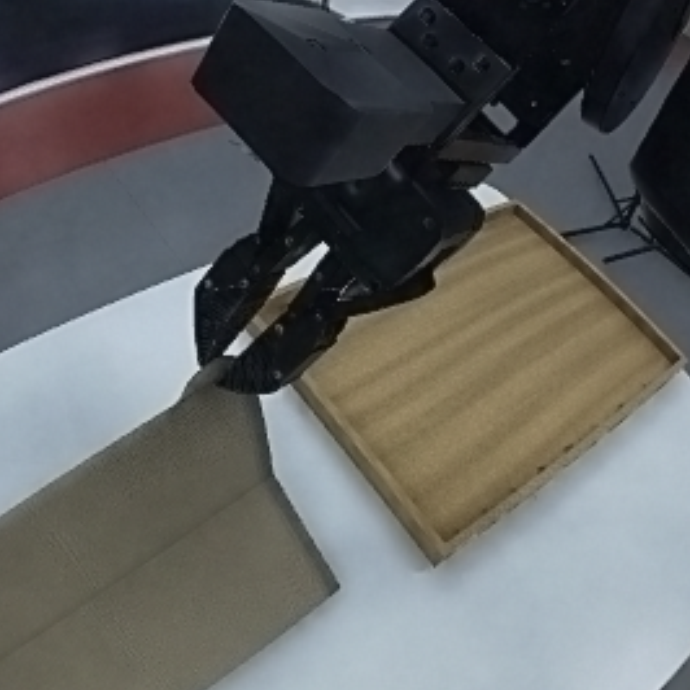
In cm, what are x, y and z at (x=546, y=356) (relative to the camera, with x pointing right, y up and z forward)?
(21.4, -0.7, 63.6)

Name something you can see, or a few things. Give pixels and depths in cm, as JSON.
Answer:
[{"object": "wooden tray", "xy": [333, 421], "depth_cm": 52.3}, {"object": "brown towel", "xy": [102, 610], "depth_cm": 34.6}]

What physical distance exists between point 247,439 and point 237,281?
128mm

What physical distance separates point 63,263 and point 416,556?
5.301ft

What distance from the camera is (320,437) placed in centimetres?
53.4

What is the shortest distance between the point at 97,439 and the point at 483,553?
0.345 m

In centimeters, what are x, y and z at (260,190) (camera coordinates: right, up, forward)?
(-27.5, 53.7, 207.7)

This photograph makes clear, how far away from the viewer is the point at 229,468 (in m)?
0.393

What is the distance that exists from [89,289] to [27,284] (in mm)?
206

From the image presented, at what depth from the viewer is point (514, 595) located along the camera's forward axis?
46.8 centimetres

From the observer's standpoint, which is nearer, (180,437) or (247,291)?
(247,291)

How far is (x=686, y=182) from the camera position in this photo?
0.573ft

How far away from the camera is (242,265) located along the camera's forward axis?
0.304 metres

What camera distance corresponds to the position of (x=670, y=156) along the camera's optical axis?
7.10 inches

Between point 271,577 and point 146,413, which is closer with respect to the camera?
point 271,577

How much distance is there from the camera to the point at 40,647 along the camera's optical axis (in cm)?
31.9

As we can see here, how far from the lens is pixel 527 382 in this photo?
0.607 meters

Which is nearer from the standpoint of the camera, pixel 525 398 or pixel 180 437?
pixel 180 437
